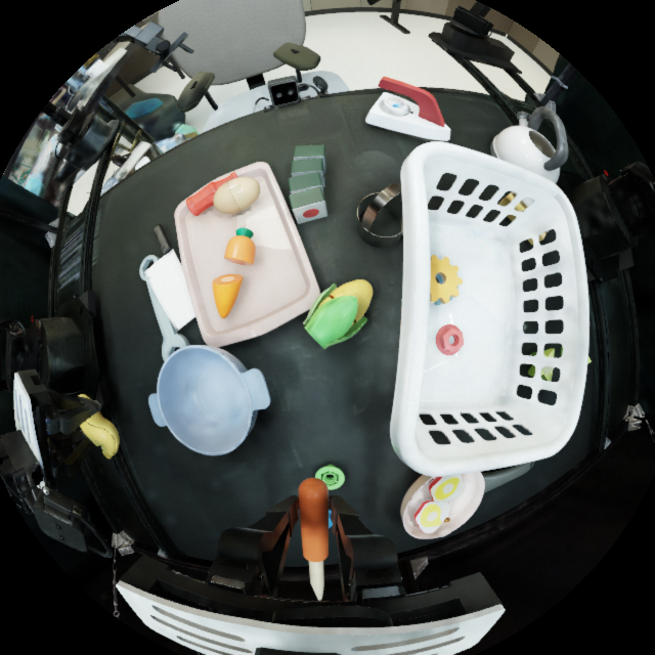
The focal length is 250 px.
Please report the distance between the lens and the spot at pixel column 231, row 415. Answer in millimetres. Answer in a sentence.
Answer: The spot at pixel column 231, row 415 has a depth from the camera of 269 mm.
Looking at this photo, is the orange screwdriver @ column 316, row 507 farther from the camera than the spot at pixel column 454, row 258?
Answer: No.
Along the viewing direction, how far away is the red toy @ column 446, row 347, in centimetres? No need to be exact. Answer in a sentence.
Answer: In this image, the depth of the red toy @ column 446, row 347 is roughly 24 cm.
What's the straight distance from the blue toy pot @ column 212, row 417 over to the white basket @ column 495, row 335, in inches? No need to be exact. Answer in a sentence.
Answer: distance from the blue toy pot @ column 212, row 417 to the white basket @ column 495, row 335 is roughly 14 in
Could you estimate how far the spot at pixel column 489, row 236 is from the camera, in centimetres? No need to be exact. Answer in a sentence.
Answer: Seen from the camera, the spot at pixel column 489, row 236 lies at a depth of 26 cm.
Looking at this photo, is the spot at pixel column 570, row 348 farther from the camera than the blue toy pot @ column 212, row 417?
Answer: No.
